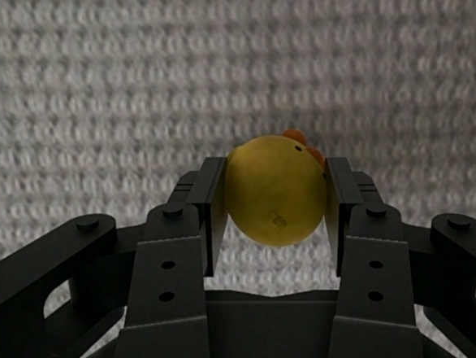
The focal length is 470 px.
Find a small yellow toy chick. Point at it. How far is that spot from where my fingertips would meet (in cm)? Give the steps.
Where the fingertips would meet: at (276, 191), depth: about 15.4 cm
Small yellow toy chick: at (280, 200), depth: about 14.0 cm
Ahead = object depth - fingertip depth = 14.0 - 15.4 = -1.4 cm
Right of the fingertips: about 0.2 cm
Down from the fingertips: about 0.1 cm
Total distance = sqrt(ahead^2 + right^2 + down^2) = sqrt((-1.4)^2 + 0.2^2 + 0.1^2) = 1.4 cm
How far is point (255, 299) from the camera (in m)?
0.086
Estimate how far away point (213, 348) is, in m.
0.073
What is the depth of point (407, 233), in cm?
11.5
